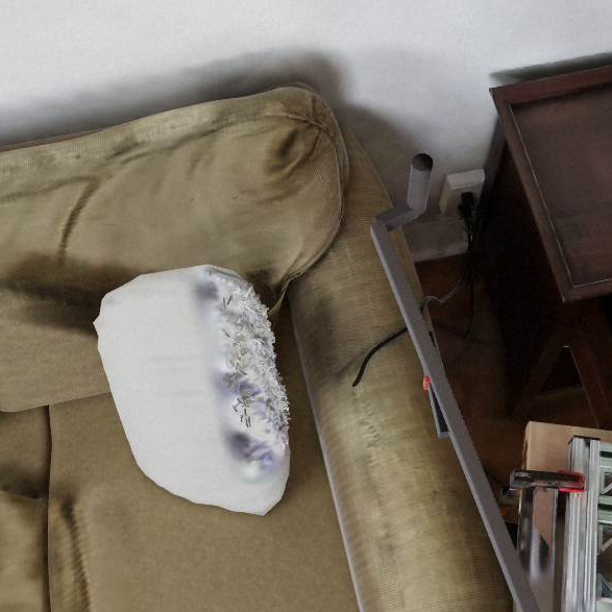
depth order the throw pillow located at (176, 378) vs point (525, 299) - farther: point (525, 299)
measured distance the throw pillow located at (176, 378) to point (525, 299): 77 cm
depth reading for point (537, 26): 168 cm
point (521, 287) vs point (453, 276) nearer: point (521, 287)
